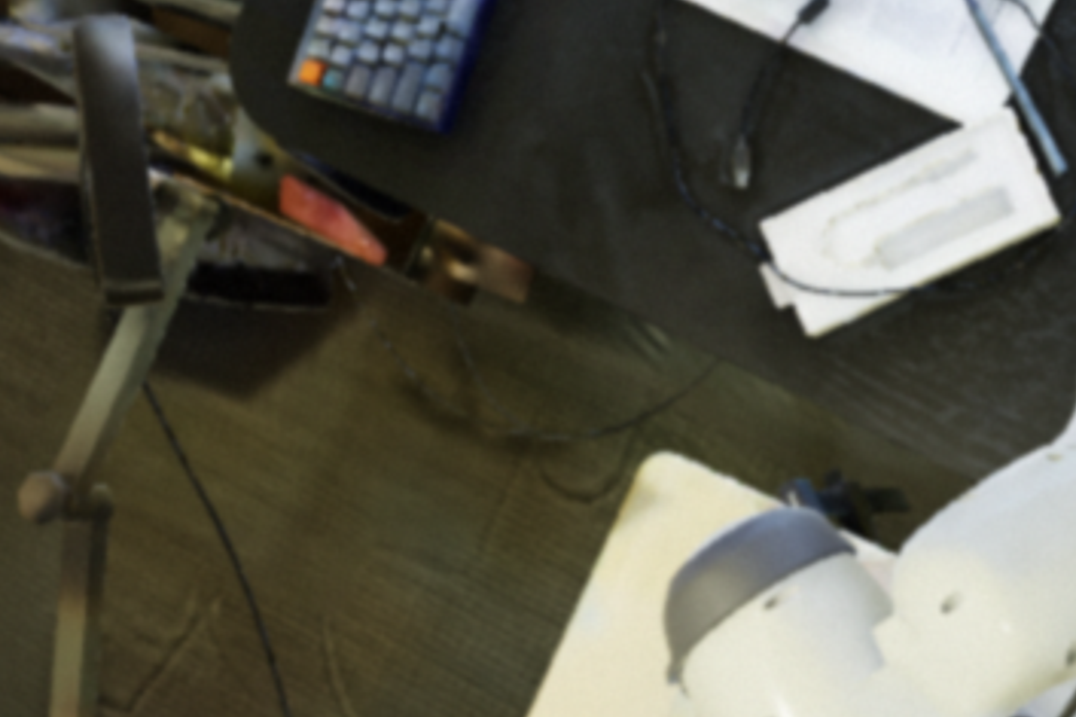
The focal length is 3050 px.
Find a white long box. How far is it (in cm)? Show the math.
Pixel: (897, 227)
Endpoints: (786, 277), (1035, 163)
Apparent span = √((1035 - 786)² + (277 - 163)²) = 274 px
Physical span ≈ 20.4 cm
Distance from the camera = focal length × physical span / apparent span = 3050 × 20.4 / 274 = 227.1 cm
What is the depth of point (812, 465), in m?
3.021
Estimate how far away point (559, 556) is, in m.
3.069
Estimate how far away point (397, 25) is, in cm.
235.0
